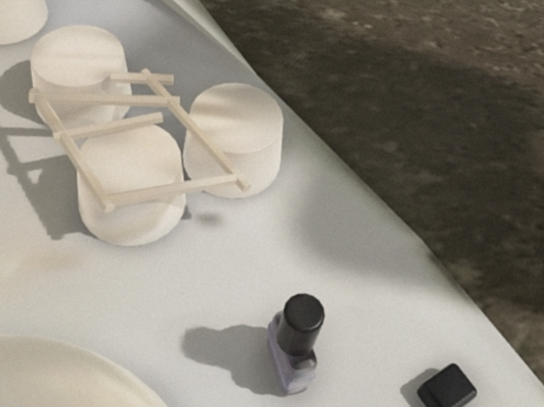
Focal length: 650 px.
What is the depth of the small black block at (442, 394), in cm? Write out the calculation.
Physical size ≈ 2.1 cm
Opposite edges: (426, 406), (467, 377)
Size in the image = sqrt((467 - 426)^2 + (406 - 377)^2) = 50 px
Distance = focal length * physical size / size in the image = 650 * 2.1 / 50 = 27.3 cm
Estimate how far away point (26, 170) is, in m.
0.327
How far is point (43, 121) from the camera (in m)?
0.349
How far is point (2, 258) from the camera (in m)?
0.295
